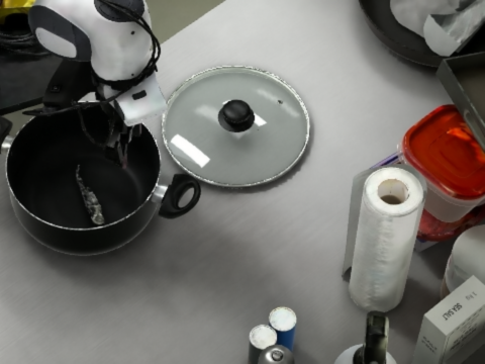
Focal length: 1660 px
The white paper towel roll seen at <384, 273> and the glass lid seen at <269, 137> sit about 0.36 meters from each other.
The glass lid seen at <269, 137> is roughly 0.25 meters across.
